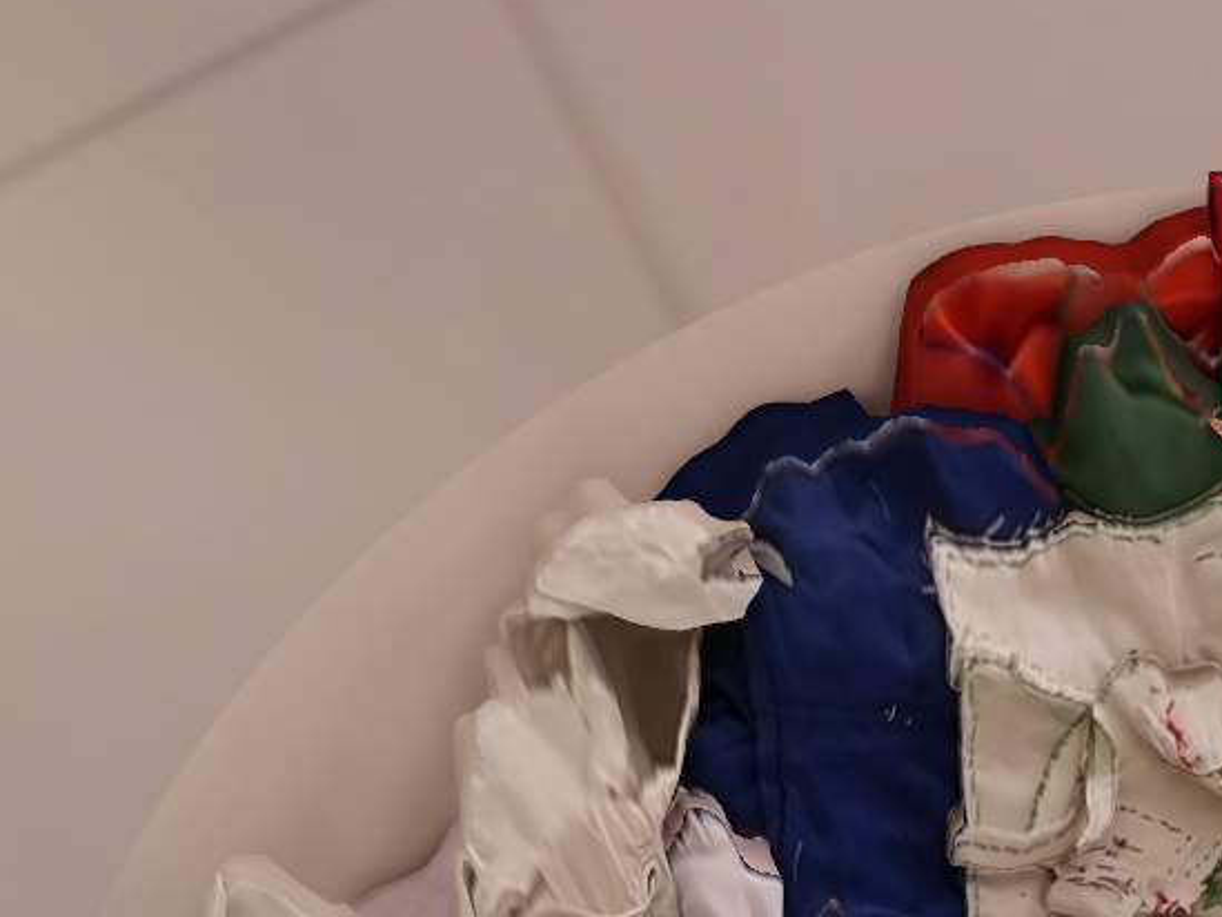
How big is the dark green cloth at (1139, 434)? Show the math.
Actual size ≈ 8.2 cm
Edges: (1088, 327), (1176, 513)
Size in the image = √((1176 − 1088)² + (513 − 327)²) = 206 px
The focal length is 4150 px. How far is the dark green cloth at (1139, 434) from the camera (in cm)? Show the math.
Distance = focal length × actual size / size in the image = 4150 × 8.2 / 206 = 165.2 cm
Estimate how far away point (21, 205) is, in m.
2.34
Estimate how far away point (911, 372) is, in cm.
158.8
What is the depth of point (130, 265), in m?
2.33
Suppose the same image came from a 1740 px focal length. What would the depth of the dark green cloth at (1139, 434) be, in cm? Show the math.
Distance = focal length × actual size / size in the image = 1740 × 8.2 / 206 = 69.3 cm
